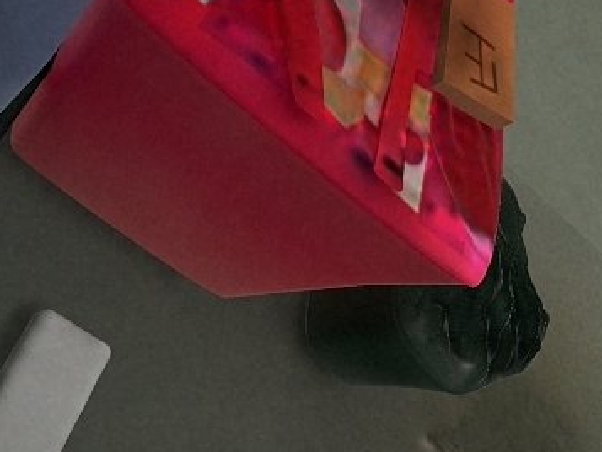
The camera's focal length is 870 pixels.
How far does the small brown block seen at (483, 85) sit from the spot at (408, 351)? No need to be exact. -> Looks like 25 cm.
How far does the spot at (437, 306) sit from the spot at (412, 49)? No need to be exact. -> Looks like 26 cm.
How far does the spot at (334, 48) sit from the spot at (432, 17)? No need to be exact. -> Looks like 9 cm.
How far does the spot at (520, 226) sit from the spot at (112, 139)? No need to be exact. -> Looks like 40 cm.
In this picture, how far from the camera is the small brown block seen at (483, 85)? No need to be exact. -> Approximately 58 cm.
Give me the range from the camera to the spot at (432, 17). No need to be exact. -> Somewhere near 58 cm.
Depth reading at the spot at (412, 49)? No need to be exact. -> That's 56 cm.
